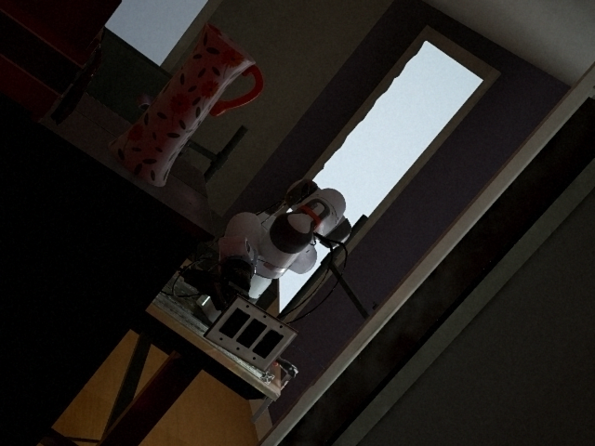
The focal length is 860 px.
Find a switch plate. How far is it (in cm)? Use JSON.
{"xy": [237, 321], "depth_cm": 185.1}
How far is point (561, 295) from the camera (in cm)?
192.3
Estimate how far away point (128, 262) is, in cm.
180.0
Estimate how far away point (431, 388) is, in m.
1.967
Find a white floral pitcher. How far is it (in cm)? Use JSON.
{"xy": [143, 145], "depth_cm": 177.3}
